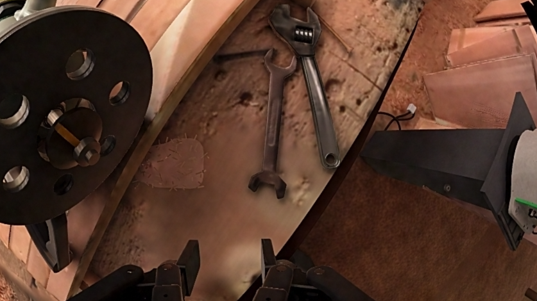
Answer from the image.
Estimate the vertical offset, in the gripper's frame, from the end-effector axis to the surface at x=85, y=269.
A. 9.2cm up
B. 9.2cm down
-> B
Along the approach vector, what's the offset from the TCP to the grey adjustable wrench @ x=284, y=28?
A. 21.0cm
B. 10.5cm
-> B
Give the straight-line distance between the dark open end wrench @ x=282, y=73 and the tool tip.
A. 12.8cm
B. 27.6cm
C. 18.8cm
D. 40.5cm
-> C
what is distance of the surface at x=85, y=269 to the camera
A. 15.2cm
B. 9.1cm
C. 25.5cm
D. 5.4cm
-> C
